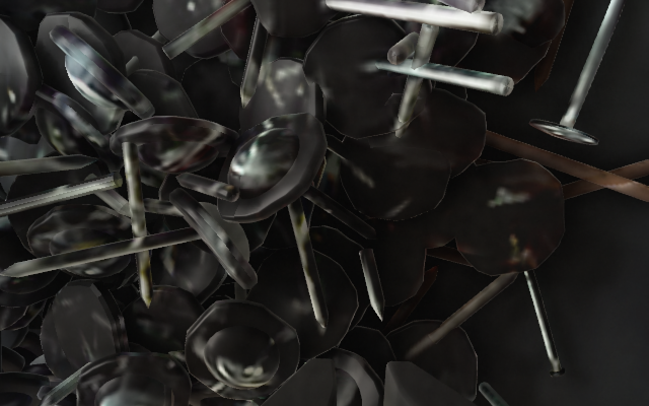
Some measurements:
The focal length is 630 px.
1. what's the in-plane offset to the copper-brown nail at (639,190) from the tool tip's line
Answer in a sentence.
Pointing the fingers straight at the copper-brown nail at (639,190) calls for a shift of 2.7 in right and 1.0 in up.
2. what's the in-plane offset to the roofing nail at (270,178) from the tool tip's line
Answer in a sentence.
Pointing the fingers straight at the roofing nail at (270,178) calls for a shift of 0.6 in left and 1.3 in up.
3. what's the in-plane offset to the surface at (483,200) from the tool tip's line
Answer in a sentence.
Pointing the fingers straight at the surface at (483,200) calls for a shift of 1.3 in right and 0.9 in up.
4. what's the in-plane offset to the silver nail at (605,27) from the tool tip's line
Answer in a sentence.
Pointing the fingers straight at the silver nail at (605,27) calls for a shift of 2.4 in right and 2.4 in up.
